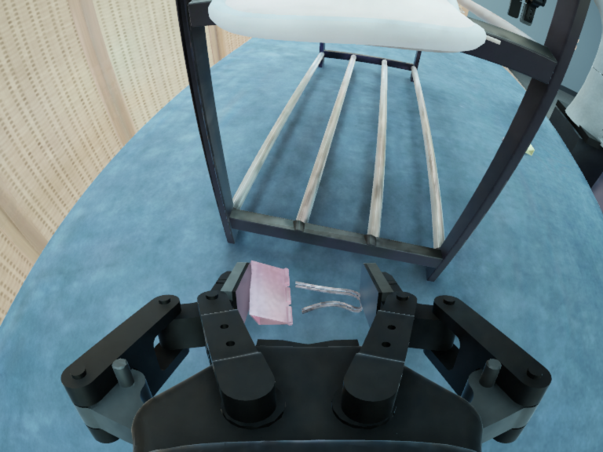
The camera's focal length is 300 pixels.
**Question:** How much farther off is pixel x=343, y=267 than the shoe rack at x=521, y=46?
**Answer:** It's 16.0cm farther away.

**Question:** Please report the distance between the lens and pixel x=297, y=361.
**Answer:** Maybe 7.5cm.

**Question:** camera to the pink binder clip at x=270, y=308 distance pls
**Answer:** Around 14.7cm.

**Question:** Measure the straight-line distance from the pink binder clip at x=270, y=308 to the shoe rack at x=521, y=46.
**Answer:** 17.2cm

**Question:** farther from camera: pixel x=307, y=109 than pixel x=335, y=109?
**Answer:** yes

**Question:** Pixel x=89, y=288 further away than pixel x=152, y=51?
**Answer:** no

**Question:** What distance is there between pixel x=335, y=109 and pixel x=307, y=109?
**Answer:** Straight line: 7.5cm.

